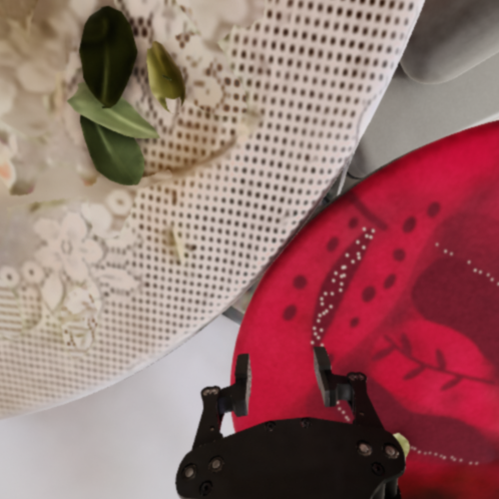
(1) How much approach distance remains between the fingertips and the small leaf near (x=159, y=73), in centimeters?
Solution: 7.4 centimeters
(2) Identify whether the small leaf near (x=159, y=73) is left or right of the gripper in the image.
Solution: Left
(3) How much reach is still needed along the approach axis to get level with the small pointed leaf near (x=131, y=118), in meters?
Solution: 0.073 meters
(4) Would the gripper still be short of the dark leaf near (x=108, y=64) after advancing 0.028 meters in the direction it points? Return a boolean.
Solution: True
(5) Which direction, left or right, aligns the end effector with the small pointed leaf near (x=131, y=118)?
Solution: Left
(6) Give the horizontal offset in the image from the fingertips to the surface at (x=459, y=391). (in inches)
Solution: 6.9 inches to the right
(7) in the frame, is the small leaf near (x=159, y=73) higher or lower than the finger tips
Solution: Higher
